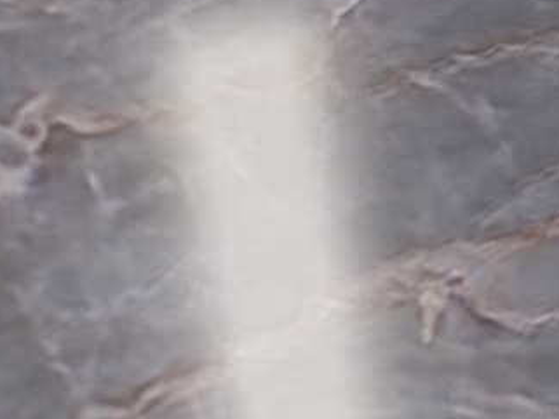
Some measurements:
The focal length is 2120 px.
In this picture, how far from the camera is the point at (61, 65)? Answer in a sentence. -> From the viewpoint of this photo, the point at (61, 65) is 11.7 inches away.
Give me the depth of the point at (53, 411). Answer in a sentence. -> The z-distance from the camera to the point at (53, 411) is 11.9 inches.
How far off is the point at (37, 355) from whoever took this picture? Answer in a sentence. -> The camera depth at the point at (37, 355) is 11.9 inches.
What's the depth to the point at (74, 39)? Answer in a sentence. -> The distance between the lens and the point at (74, 39) is 11.7 inches.
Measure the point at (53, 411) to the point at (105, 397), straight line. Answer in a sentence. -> The vector from the point at (53, 411) to the point at (105, 397) has a length of 0.3 inches.
